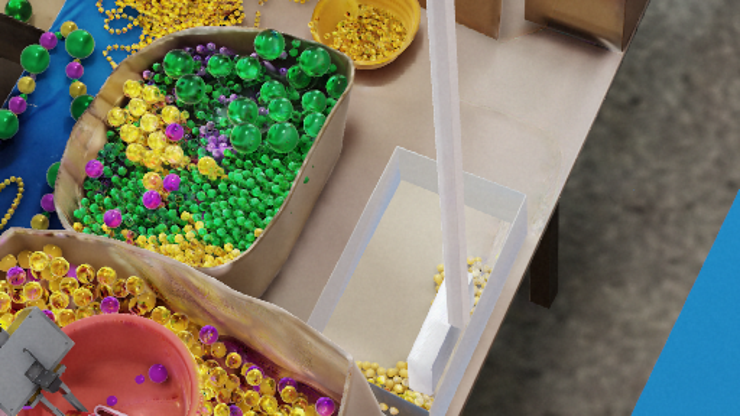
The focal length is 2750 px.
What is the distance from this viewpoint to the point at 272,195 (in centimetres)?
435.4

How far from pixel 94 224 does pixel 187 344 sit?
1.061ft

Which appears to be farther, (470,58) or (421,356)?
(470,58)

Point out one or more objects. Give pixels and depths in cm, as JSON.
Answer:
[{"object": "clear plastic tray", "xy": [510, 202], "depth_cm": 438.5}]

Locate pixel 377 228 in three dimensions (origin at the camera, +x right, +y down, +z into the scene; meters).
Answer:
(0.013, 0.034, 4.436)

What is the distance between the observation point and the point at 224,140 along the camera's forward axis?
4439 mm

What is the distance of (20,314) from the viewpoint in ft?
13.37

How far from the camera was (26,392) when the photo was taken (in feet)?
13.22

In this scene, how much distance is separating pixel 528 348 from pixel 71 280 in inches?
42.49

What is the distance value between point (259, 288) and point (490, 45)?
61.0 centimetres

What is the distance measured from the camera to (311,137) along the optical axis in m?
4.39

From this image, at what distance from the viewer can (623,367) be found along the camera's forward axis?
4.97m

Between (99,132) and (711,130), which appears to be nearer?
(99,132)

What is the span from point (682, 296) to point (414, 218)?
31.16 inches

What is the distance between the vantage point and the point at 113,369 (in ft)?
13.79

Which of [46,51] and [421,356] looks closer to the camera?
[421,356]

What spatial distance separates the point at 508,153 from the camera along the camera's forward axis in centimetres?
453.0

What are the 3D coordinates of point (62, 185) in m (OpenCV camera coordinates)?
(-0.492, -0.036, 4.408)
